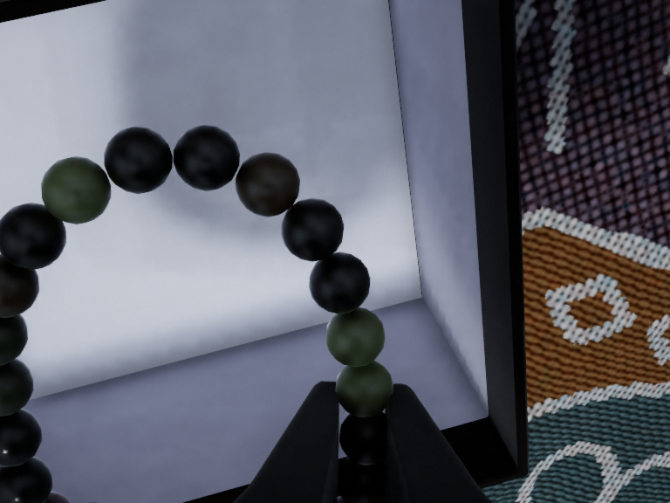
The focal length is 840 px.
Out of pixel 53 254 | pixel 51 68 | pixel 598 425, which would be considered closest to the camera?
pixel 53 254

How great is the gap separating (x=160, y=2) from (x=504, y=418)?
0.100 metres

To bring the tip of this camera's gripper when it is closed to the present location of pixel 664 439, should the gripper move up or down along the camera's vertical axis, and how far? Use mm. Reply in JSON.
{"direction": "down", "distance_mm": 34}

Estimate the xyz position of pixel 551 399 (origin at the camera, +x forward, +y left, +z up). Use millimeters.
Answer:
(230, -59, -41)

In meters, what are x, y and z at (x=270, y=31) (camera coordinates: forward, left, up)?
(0.161, 0.013, 0.042)

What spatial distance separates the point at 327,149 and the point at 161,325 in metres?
0.055

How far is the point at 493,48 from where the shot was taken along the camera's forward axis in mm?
114

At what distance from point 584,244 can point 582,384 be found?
0.044m

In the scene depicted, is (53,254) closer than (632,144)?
Yes

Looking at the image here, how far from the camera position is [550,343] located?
0.222m

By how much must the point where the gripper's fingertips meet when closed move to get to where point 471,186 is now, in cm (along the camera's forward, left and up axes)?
(2.1, -1.9, 3.4)

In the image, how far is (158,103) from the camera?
16.4cm

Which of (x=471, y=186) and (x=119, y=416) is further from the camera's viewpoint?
(x=119, y=416)

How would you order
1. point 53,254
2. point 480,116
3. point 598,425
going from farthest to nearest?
point 598,425, point 480,116, point 53,254

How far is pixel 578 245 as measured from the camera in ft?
0.689

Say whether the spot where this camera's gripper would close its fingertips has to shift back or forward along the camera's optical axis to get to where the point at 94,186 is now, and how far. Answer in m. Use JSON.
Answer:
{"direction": "back", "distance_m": 0.026}

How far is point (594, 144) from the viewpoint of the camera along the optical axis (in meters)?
0.196

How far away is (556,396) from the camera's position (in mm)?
230

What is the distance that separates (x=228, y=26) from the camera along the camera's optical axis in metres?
0.159

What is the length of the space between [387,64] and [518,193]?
5.8 centimetres

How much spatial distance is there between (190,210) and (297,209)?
0.268 ft

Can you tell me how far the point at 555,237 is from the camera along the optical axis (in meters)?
0.207

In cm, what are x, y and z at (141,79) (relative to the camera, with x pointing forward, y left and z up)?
(16.1, 3.7, 3.3)

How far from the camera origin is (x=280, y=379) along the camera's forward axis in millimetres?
186

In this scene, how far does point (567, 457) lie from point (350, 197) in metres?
0.118

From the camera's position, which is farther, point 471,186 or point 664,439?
point 664,439

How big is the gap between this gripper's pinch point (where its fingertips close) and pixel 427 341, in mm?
72
